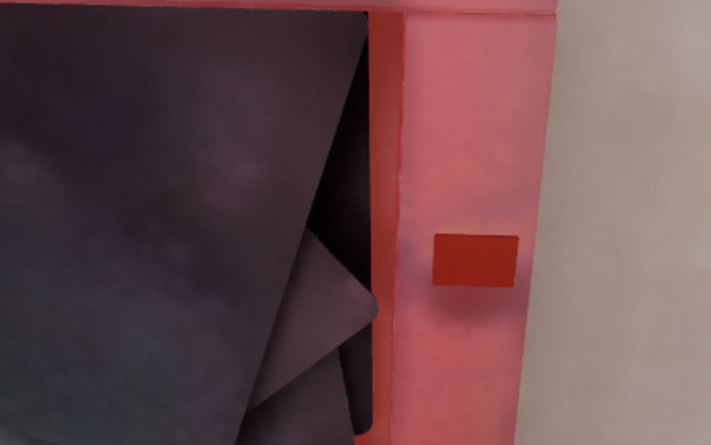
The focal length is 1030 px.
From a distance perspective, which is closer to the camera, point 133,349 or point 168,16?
point 168,16

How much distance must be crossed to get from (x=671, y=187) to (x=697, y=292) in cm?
2.0

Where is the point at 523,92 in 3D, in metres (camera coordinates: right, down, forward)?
(0.012, -0.010, 0.076)

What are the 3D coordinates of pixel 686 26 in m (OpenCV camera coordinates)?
(0.048, -0.028, 0.150)

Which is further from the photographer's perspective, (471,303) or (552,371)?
(552,371)

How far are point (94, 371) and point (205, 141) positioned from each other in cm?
4.4

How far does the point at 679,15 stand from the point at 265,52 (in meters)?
0.060

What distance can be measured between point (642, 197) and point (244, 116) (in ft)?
0.210

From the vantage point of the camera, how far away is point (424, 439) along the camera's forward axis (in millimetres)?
90

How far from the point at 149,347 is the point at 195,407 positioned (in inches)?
0.51

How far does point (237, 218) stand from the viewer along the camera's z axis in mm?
150

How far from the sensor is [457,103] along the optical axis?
0.252 feet

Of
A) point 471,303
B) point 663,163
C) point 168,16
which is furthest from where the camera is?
point 663,163

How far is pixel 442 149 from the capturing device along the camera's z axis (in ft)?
0.257

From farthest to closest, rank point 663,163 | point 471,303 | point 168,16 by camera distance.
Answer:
point 663,163
point 168,16
point 471,303

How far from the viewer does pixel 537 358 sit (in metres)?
0.175

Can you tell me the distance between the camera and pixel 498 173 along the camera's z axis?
0.079 metres

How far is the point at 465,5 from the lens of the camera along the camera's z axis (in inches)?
2.90

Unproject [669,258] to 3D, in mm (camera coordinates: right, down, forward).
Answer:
(51, 6, 166)

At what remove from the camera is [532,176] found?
0.259ft

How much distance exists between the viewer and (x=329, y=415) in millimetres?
174

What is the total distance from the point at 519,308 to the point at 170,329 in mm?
87

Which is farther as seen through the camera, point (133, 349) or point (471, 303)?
point (133, 349)
